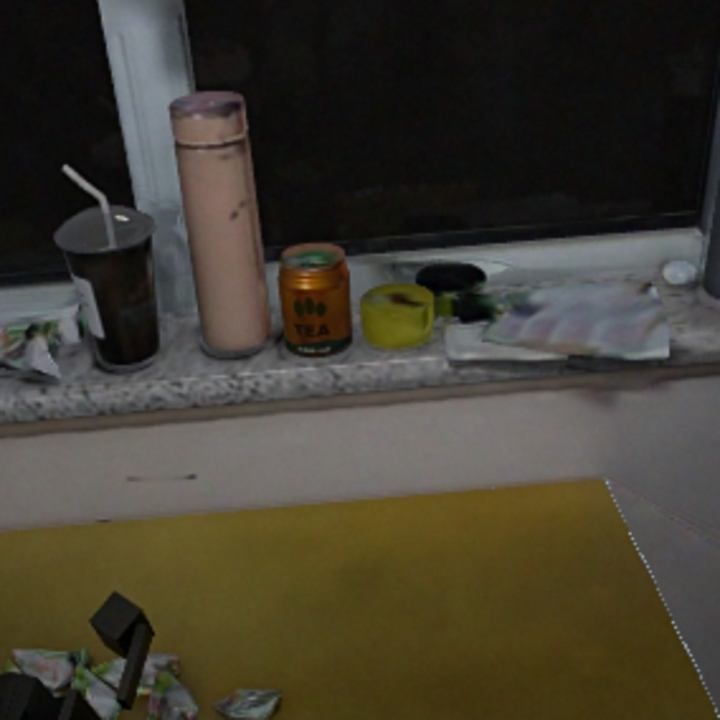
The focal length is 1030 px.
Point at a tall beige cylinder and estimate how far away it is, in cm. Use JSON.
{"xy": [219, 300], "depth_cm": 95.3}
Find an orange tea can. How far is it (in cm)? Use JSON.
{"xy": [310, 297], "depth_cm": 92.8}
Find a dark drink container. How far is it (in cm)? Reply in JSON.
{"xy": [133, 338], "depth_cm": 95.8}
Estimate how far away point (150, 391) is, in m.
0.958
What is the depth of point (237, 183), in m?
0.896
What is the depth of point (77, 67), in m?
0.950
